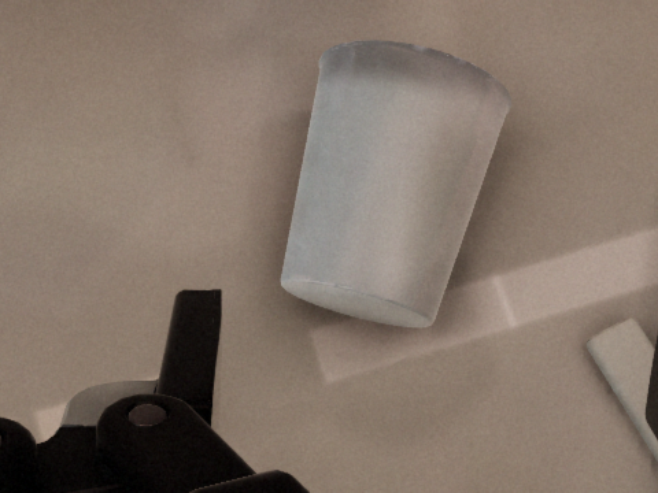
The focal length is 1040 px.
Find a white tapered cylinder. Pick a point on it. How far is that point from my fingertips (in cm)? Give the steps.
Where the fingertips would meet: pixel (430, 329), depth: about 17.4 cm
White tapered cylinder: pixel (359, 259), depth: about 21.0 cm
Ahead = object depth - fingertip depth = 21.0 - 17.4 = 3.6 cm
Right of the fingertips: about -0.8 cm
Down from the fingertips: about -1.1 cm
Distance = sqrt(ahead^2 + right^2 + down^2) = sqrt(3.6^2 + (-0.8)^2 + (-1.1)^2) = 3.8 cm
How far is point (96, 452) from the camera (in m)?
0.123
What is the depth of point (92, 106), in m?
0.258
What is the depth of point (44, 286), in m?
0.245
